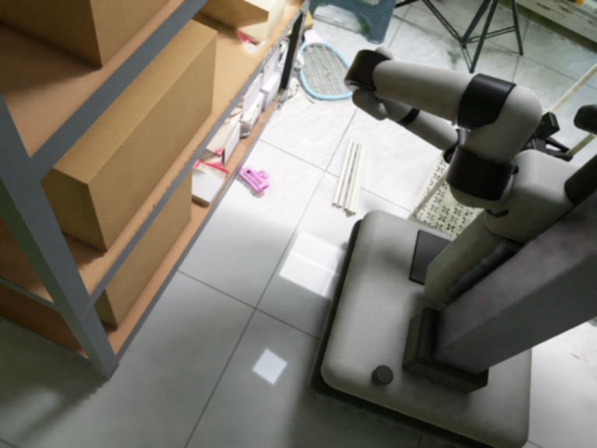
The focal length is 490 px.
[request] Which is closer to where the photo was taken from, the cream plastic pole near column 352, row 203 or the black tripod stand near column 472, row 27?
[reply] Going with the cream plastic pole.
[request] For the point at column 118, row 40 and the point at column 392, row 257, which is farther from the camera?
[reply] the point at column 392, row 257
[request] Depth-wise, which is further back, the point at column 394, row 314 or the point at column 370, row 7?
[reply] The point at column 370, row 7 is the farther one.
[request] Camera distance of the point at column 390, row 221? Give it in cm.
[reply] The camera is 126cm from the point at column 390, row 221.
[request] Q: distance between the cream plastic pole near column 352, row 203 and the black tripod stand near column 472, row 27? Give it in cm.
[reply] Approximately 87cm.
